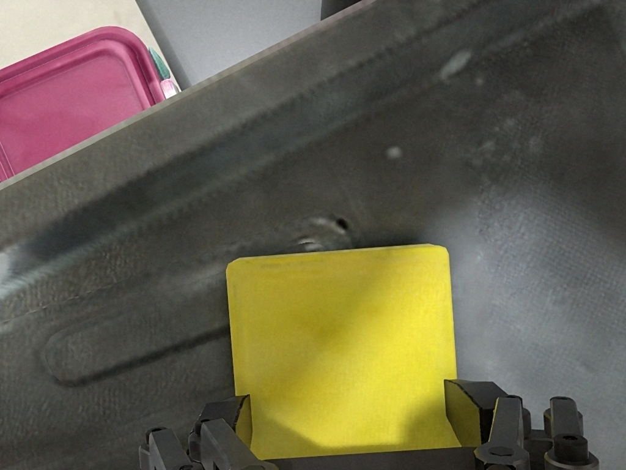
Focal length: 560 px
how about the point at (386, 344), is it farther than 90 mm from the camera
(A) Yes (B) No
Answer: A
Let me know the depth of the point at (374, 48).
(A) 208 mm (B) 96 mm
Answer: A
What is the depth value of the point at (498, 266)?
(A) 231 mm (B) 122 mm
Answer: A
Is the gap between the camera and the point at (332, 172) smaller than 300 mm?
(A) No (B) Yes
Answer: B
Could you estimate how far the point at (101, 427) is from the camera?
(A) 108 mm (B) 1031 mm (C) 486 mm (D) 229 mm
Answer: D
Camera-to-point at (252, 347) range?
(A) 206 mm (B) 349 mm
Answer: A
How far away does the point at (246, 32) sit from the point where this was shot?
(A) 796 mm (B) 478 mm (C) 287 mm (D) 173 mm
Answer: A
